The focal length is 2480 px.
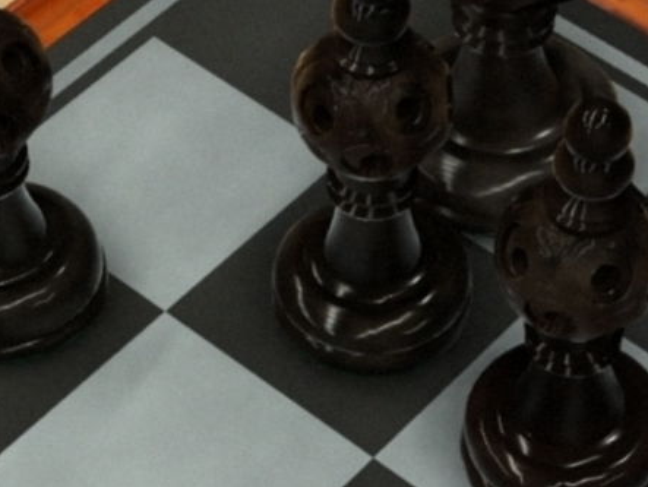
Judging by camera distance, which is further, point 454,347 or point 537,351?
point 454,347

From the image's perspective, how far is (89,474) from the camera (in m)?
0.339

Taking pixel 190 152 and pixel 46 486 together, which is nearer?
pixel 46 486

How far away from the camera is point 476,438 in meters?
0.331

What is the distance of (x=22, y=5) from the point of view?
1.322 ft

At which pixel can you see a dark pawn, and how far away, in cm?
[360,296], 34.4 cm

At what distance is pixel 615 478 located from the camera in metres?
0.326

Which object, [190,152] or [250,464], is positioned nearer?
[250,464]

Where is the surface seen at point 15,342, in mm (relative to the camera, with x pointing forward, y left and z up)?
(349, 43, -14)

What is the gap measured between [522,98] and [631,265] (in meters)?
0.065

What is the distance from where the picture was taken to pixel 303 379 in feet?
1.146

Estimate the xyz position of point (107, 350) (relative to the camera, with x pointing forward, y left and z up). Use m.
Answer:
(0.353, 0.031, -0.015)

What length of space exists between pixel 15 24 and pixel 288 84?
72 millimetres

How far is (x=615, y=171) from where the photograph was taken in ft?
0.954

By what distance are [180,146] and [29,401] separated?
0.170ft

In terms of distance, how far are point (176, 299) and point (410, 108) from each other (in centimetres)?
5.7

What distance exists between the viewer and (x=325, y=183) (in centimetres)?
37.3

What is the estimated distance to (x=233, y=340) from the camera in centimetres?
35.4
